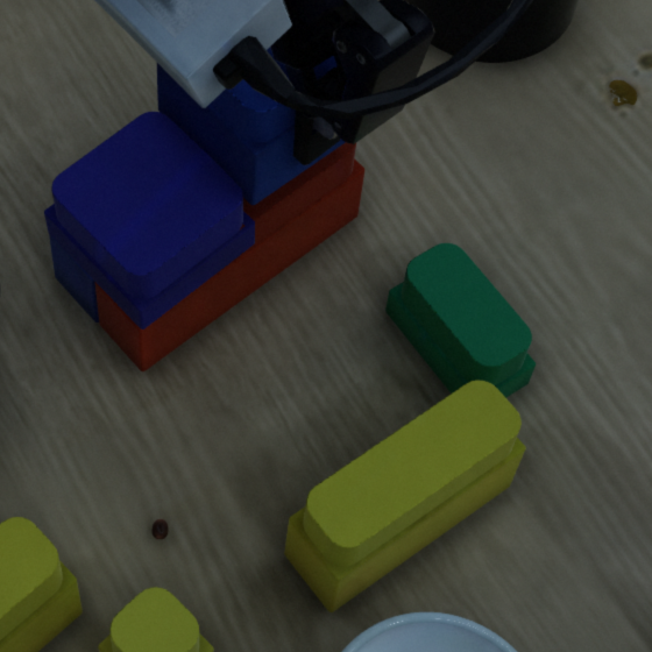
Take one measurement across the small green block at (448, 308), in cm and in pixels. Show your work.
Physical size ≈ 7.2 cm
Opposite edges: (410, 260), (515, 392)
Apparent size = √((515 − 410)² + (392 − 260)²) = 169 px
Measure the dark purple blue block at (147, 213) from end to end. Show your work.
Physical size ≈ 7.2 cm
Opposite edges: (96, 147), (202, 284)
Apparent size = √((202 − 96)² + (284 − 147)²) = 173 px
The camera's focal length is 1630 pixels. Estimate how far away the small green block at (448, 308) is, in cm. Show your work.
Depth = focal length × physical size ÷ apparent size = 1630 × 7.2 ÷ 169 = 69.4 cm
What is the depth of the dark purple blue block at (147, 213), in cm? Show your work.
Depth = focal length × physical size ÷ apparent size = 1630 × 7.2 ÷ 173 = 67.8 cm
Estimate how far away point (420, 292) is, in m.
0.676
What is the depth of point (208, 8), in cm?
46.0
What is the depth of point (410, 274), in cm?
68.0
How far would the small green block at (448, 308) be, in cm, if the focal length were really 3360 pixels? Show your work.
Depth = focal length × physical size ÷ apparent size = 3360 × 7.2 ÷ 169 = 143.1 cm
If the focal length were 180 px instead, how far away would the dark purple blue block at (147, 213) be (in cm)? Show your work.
Depth = focal length × physical size ÷ apparent size = 180 × 7.2 ÷ 173 = 7.5 cm
